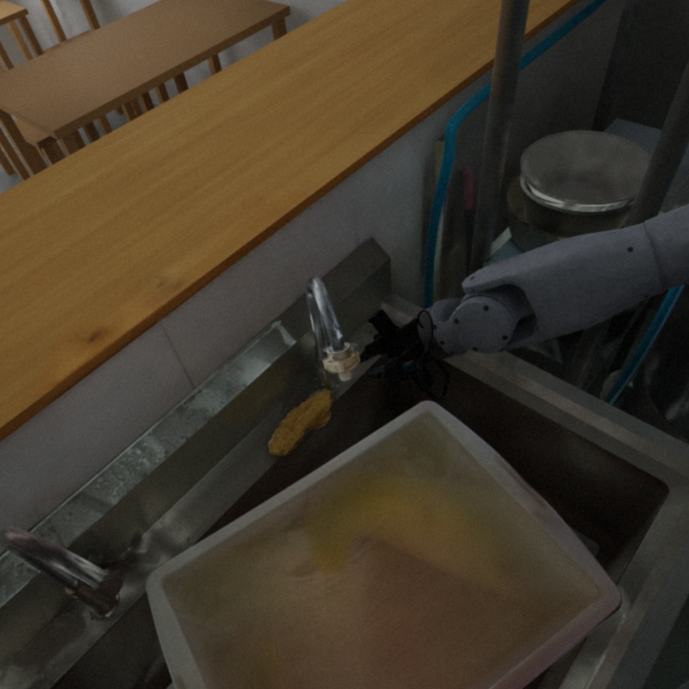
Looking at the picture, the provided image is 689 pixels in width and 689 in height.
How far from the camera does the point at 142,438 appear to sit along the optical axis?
805 millimetres

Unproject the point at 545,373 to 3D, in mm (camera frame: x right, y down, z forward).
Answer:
(345, 52, 952)

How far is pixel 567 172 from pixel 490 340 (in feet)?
1.960

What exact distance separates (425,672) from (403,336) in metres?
0.434

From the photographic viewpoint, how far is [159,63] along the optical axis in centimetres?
208.1

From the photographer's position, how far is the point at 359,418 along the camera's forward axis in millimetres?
1085

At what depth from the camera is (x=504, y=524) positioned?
0.760 meters

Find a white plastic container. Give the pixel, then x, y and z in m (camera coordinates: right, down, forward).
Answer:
(190, 675), at (-0.188, 0.404, 0.652)

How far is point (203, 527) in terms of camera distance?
2.774ft

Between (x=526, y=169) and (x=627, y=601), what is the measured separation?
75.0cm

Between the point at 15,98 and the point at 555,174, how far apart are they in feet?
6.196

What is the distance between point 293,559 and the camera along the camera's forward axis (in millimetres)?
758

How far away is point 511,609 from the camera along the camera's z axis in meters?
0.692

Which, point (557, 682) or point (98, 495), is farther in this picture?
point (98, 495)

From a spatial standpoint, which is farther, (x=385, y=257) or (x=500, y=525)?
(x=385, y=257)

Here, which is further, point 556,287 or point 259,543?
point 259,543

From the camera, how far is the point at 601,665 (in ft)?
2.205

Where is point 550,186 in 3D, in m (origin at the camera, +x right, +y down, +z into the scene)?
(0.405, -0.308, 1.113)
